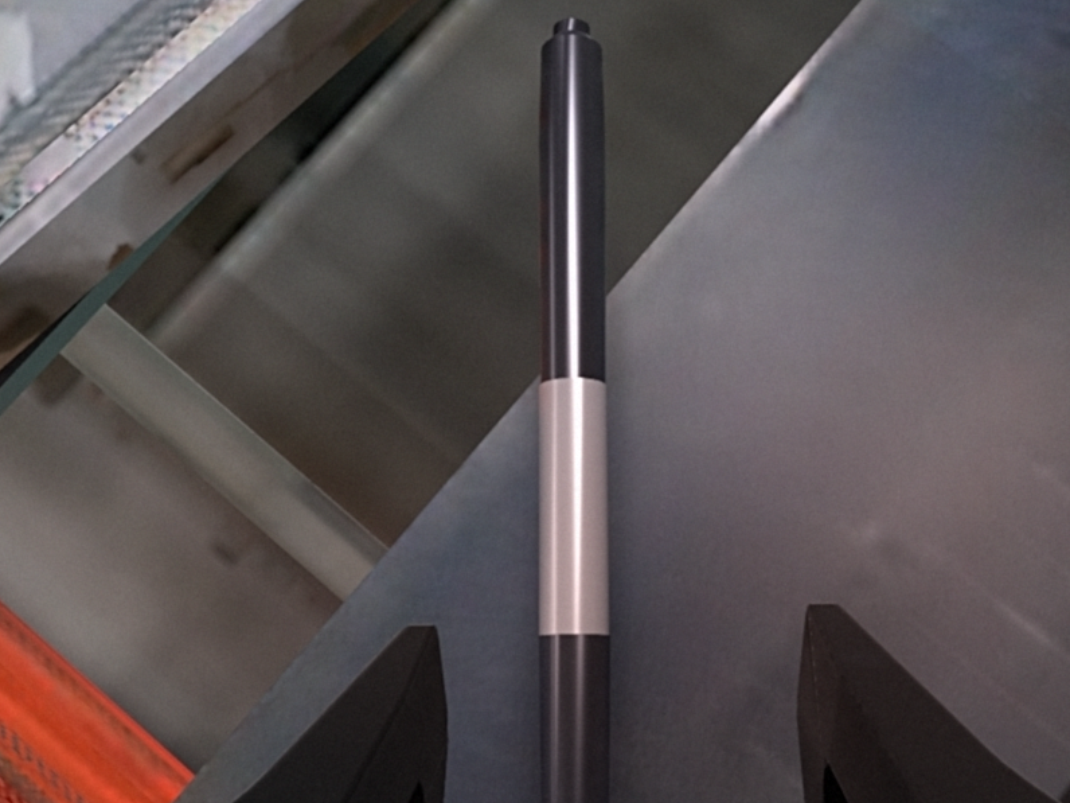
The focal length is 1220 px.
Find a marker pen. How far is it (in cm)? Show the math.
Position in the image: (582, 725)
Endpoints: (539, 475), (607, 475)
Apparent span = 607 - 539 = 68 px
Real span ≈ 1.0 cm
Distance from the camera = focal length × real span / apparent span = 1220 × 1.0 / 68 = 17.9 cm
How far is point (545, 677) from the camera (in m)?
0.18
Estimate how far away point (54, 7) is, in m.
0.18
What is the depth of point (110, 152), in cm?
18.0
